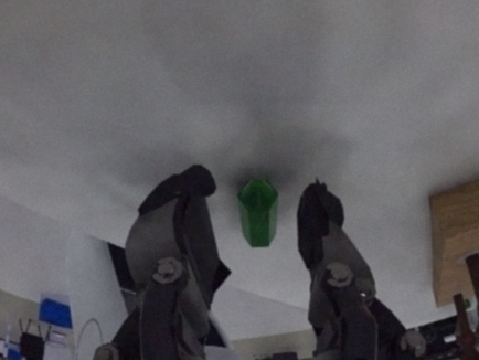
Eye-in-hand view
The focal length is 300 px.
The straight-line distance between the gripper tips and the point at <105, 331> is 0.290 m.
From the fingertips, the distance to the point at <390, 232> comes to 0.106 m.
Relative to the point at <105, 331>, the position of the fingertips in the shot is higher.
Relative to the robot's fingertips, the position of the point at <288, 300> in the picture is lower.
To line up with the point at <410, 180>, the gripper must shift right.
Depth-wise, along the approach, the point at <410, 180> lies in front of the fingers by 0.009 m.
